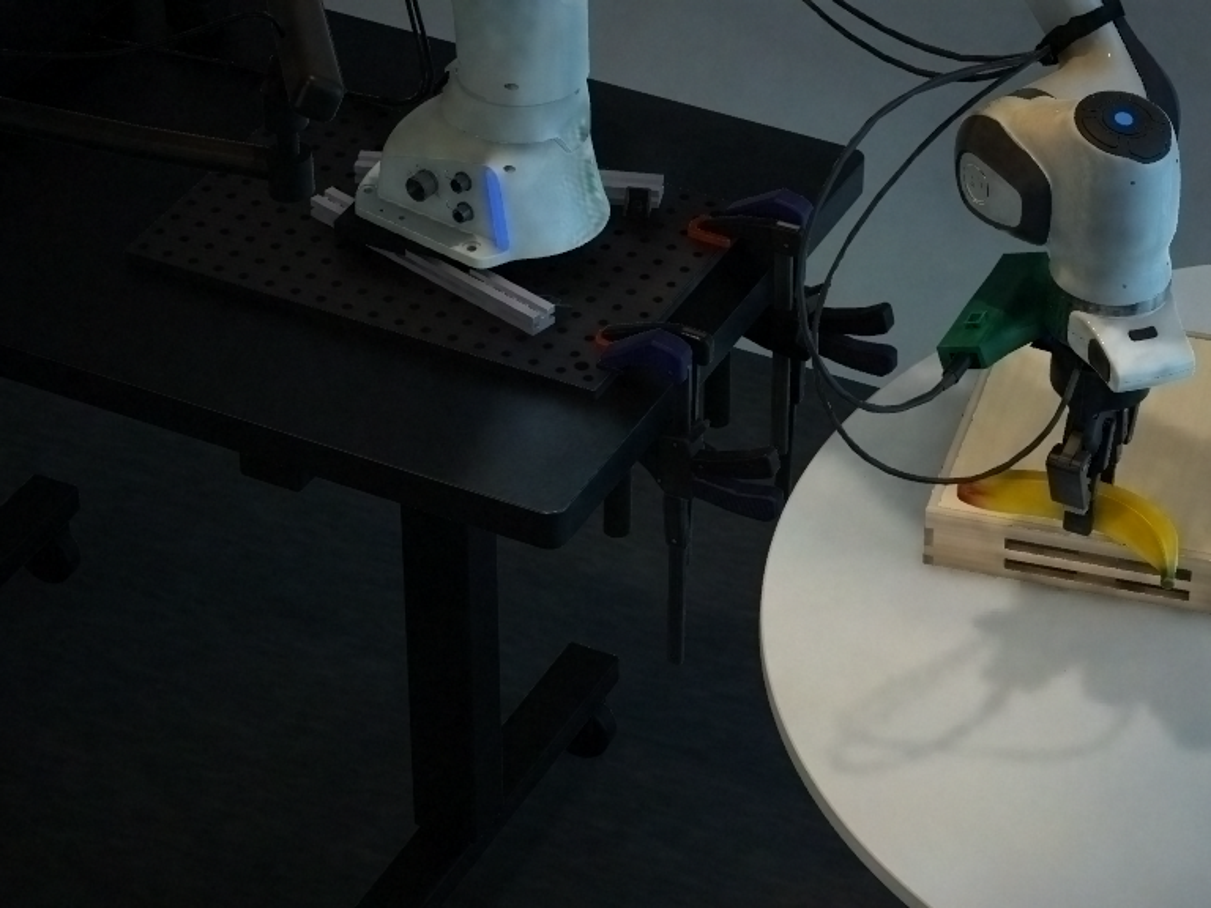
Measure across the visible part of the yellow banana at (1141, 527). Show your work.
Physical size ≈ 3.6 cm
Edge pixels: (1127, 545), (1157, 509)
Apparent size = sqrt((1157 - 1127)^2 + (545 - 509)^2) = 47 px
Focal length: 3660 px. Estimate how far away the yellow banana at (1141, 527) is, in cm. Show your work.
Distance from the camera = focal length * physical size / apparent size = 3660 * 3.6 / 47 = 280.3 cm
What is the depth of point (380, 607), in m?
4.06
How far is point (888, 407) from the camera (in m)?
2.59
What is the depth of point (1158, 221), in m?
2.56
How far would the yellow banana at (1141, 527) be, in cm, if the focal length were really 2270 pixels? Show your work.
Distance from the camera = focal length * physical size / apparent size = 2270 * 3.6 / 47 = 173.9 cm
